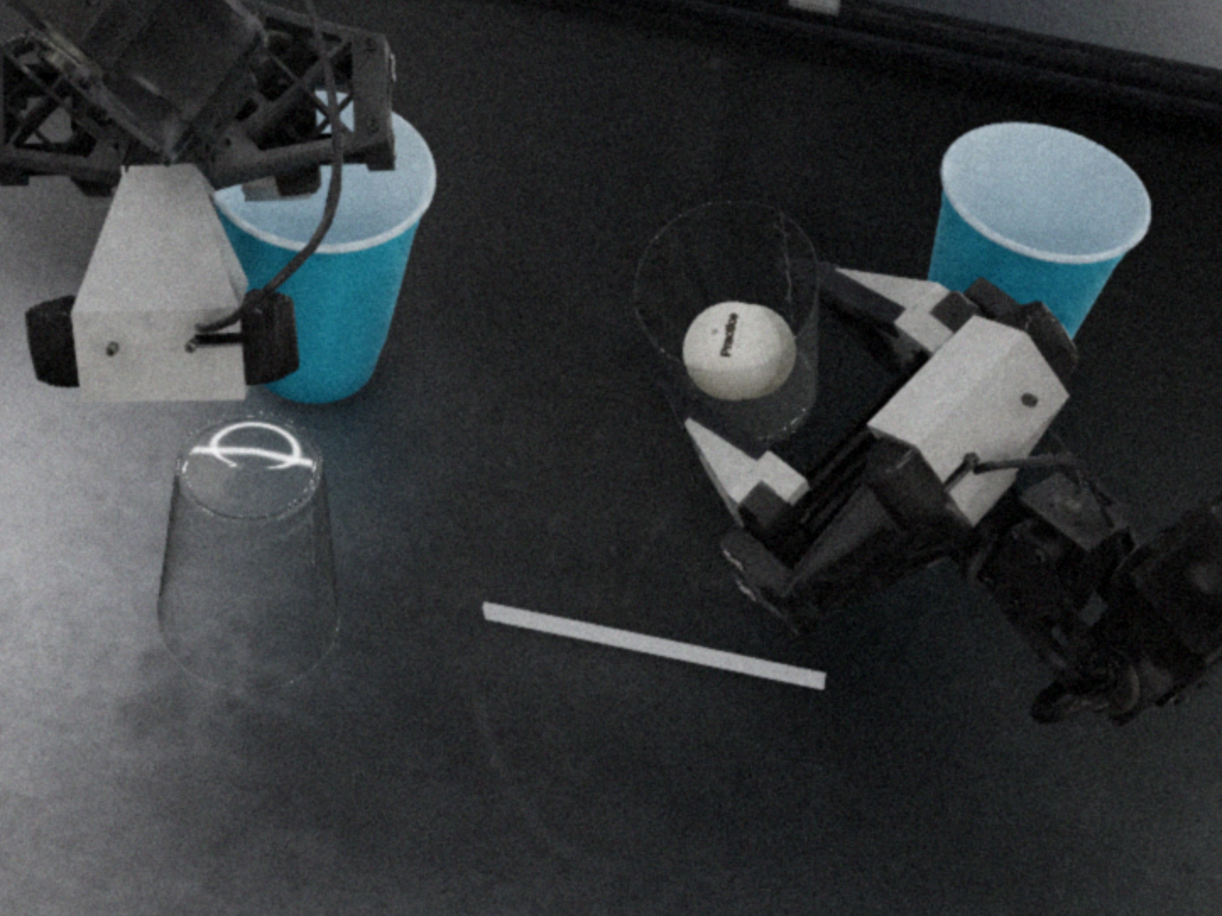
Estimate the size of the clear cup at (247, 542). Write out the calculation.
True size: about 11.4 cm
Edge pixels: (247, 411), (247, 691)
Size in pixels = 691 - 411 = 280 px
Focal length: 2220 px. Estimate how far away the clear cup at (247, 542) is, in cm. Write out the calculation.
Depth = focal length * true size / size in pixels = 2220 * 11.4 / 280 = 90.4 cm
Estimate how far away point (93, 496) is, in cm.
94.0
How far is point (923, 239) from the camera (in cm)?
109.5
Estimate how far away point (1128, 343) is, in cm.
106.6
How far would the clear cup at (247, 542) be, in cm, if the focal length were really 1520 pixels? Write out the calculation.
Depth = focal length * true size / size in pixels = 1520 * 11.4 / 280 = 61.9 cm
